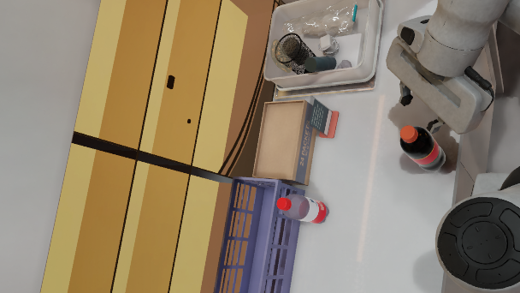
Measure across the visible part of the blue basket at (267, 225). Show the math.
True span ≈ 21.0 cm
Edges: (219, 256), (293, 268)
Span in pixels = sqrt((293 - 219)^2 + (268 - 256)^2) = 75 px
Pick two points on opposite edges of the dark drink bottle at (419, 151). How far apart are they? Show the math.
True span ≈ 6.1 cm
Edges: (412, 160), (433, 138)
Span in pixels = sqrt((433 - 412)^2 + (160 - 138)^2) = 30 px
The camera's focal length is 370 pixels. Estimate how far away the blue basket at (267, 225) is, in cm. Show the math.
Depth = focal length * true span / span in pixels = 370 * 21.0 / 75 = 103.6 cm
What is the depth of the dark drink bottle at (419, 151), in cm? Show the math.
Depth = focal length * true span / span in pixels = 370 * 6.1 / 30 = 75.2 cm
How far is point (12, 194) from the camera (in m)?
0.346
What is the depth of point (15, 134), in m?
0.345
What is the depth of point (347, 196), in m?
1.016
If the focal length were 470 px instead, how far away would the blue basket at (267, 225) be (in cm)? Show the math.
Depth = focal length * true span / span in pixels = 470 * 21.0 / 75 = 131.6 cm
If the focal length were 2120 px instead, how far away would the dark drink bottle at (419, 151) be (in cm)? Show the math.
Depth = focal length * true span / span in pixels = 2120 * 6.1 / 30 = 431.1 cm
